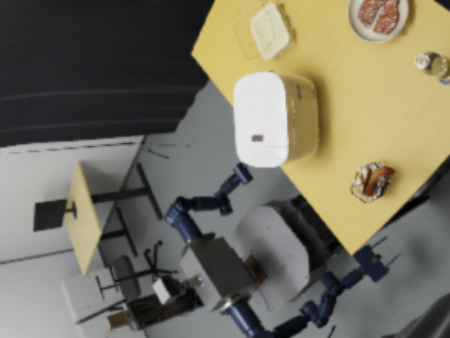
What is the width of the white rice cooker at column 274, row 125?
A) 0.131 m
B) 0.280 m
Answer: B
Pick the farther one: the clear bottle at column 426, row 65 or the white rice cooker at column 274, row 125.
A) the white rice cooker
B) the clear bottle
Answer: A
